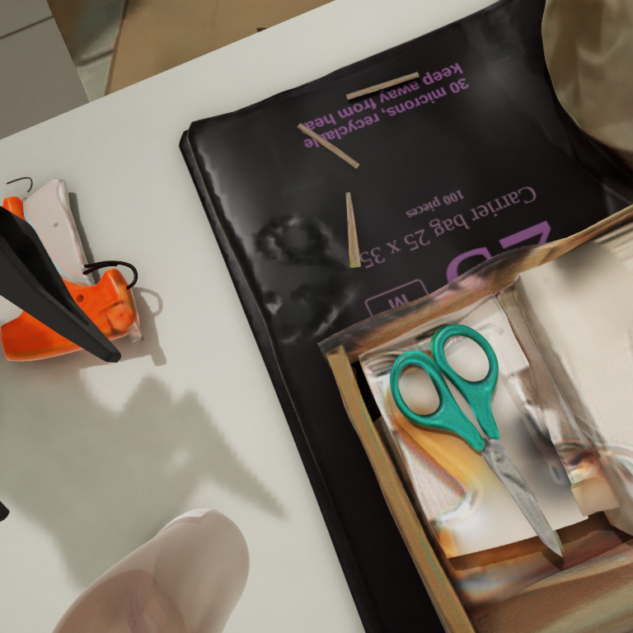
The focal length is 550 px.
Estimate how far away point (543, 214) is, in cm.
34.4
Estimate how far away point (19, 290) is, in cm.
17.6
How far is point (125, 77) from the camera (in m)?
0.527
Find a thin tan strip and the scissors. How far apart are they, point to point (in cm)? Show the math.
Thin tan strip: pixel (359, 94), depth ≈ 36.5 cm
Scissors: pixel (476, 400), depth ≈ 29.3 cm
Difference in the image plane ≈ 20.2 cm
Depth difference = 36.5 - 29.3 = 7.2 cm
Total distance = √(difference in the image plane² + depth difference²) = √(20.2² + 7.2²) = 21.4 cm
